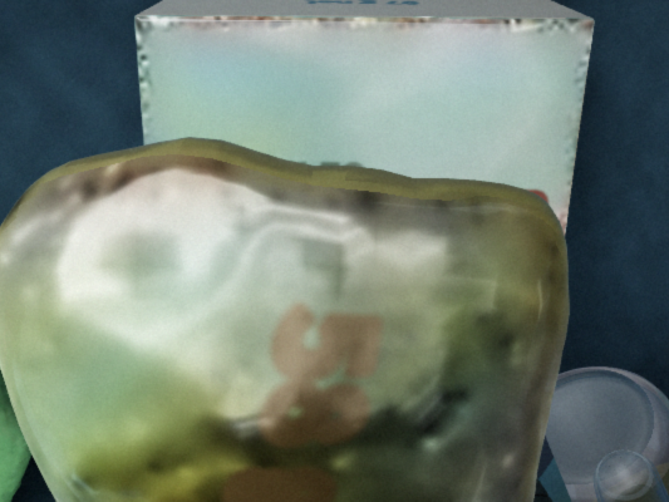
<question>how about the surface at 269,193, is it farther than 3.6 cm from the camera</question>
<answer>Yes.</answer>
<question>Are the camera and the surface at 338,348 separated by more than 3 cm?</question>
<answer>Yes.</answer>
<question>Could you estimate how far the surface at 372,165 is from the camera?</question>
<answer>Approximately 18.3 cm.</answer>
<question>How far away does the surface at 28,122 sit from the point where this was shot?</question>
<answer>Approximately 23.1 cm.</answer>
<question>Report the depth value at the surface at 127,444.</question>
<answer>Approximately 7.7 cm.</answer>
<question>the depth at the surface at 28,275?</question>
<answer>Approximately 7.7 cm.</answer>
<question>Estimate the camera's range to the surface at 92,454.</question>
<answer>Approximately 7.8 cm.</answer>
